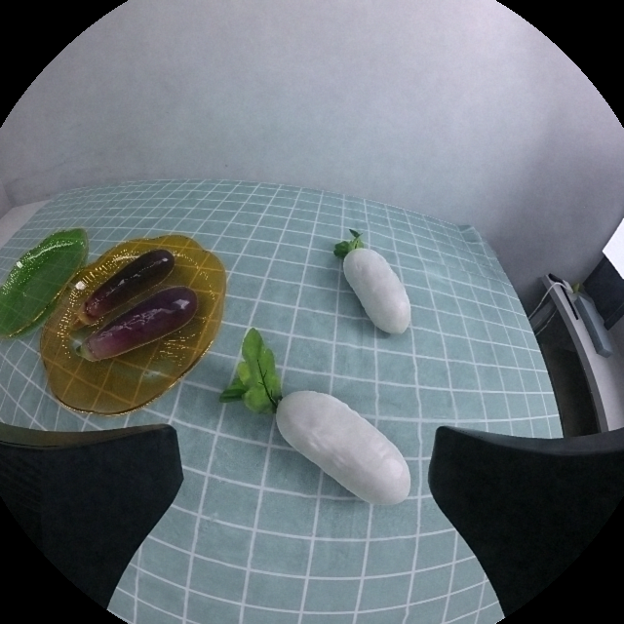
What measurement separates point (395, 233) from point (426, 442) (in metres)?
0.355

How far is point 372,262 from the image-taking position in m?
0.282

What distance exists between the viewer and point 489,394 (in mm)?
243

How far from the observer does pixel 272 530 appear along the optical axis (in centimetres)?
14.5

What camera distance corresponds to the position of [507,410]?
229mm

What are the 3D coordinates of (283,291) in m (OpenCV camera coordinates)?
(-0.035, -0.026, 0.305)

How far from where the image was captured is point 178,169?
49.5 cm

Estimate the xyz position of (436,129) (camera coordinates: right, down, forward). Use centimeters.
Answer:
(25.0, -36.8, 36.3)

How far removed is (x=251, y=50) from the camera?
0.277m

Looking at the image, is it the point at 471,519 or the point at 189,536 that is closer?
the point at 471,519

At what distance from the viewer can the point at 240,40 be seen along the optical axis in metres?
0.258

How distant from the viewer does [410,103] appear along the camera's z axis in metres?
0.336

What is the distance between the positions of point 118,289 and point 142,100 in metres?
0.513

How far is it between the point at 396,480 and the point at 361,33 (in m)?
0.626

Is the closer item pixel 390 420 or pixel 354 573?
pixel 354 573

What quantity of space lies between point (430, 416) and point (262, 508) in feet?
0.595

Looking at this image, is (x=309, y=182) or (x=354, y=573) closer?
(x=354, y=573)

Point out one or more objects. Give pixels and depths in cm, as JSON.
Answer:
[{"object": "white radish", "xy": [385, 311], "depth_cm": 25.7}, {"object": "grey flat box", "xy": [584, 305], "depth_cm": 43.6}]
